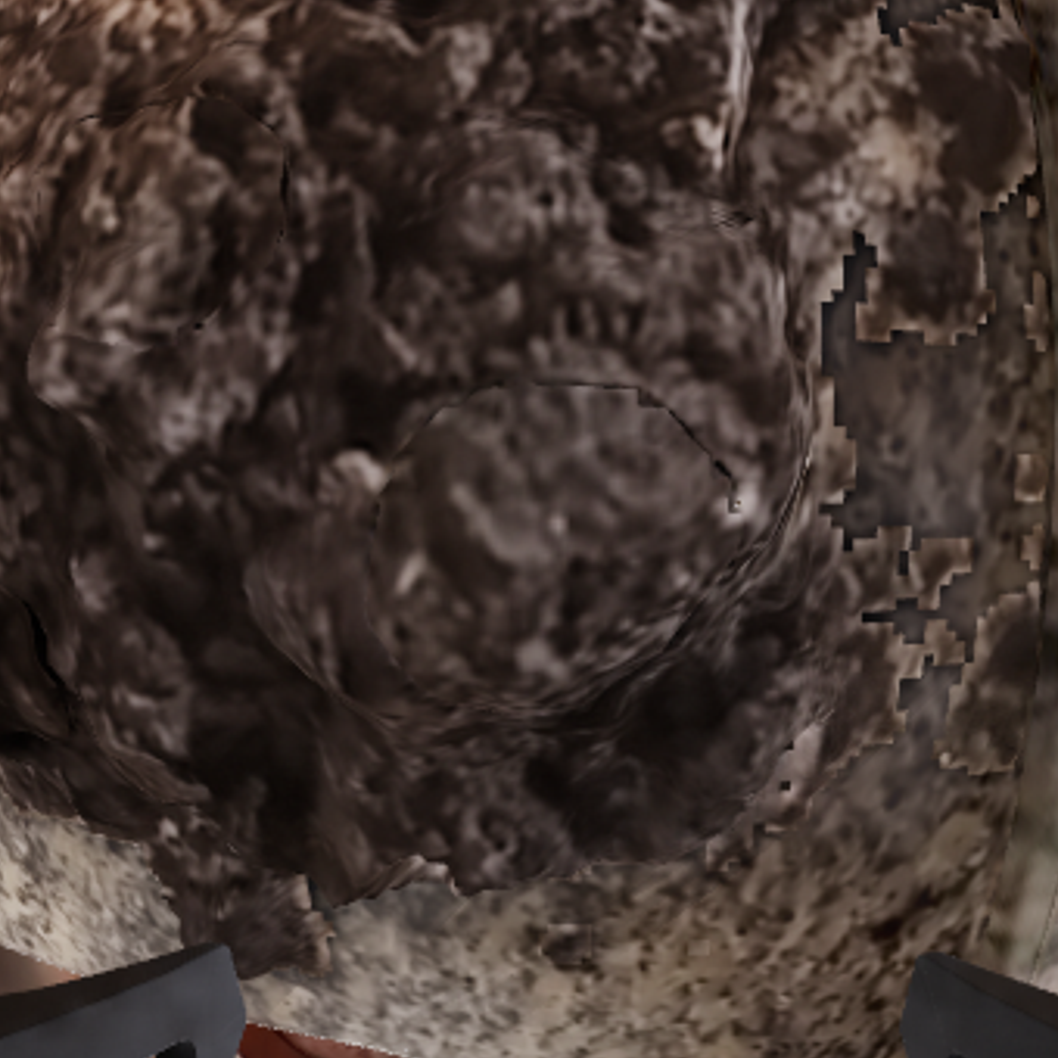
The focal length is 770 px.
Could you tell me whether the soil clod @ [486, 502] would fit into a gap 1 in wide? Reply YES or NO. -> NO
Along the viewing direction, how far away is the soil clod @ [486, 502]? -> 8.6 cm
